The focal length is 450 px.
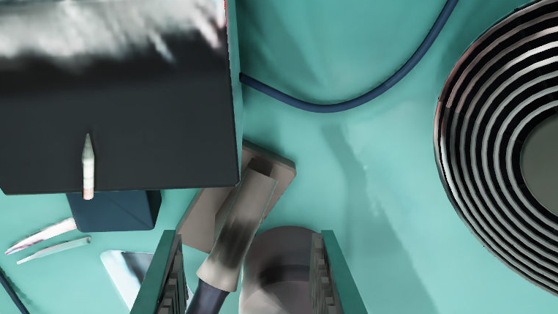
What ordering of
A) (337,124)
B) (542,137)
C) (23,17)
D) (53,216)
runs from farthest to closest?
(53,216)
(337,124)
(542,137)
(23,17)

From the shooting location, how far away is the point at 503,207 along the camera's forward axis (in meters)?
0.285

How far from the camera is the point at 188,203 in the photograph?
0.381 meters

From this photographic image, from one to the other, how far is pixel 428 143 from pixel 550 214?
9.4cm

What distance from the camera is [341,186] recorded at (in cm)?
37.8

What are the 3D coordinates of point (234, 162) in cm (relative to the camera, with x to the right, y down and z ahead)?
(-2.4, 0.3, 24.6)

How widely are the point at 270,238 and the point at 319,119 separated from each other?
0.114 meters

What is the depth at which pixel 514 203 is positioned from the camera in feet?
0.914

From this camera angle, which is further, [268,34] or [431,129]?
[431,129]

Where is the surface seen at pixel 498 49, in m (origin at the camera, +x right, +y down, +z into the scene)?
(0.133, -0.065, 0.283)

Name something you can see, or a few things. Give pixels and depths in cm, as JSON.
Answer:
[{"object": "tweezers", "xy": [33, 238], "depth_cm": 38.8}, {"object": "black soldering station", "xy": [120, 62], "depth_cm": 21.1}]

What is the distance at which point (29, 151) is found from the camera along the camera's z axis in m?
0.236

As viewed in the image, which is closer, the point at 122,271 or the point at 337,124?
the point at 337,124

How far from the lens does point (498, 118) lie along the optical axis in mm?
297

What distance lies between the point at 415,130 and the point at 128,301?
0.314 metres

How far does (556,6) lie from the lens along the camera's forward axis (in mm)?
253

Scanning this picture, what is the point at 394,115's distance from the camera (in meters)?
0.343

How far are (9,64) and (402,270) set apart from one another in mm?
366
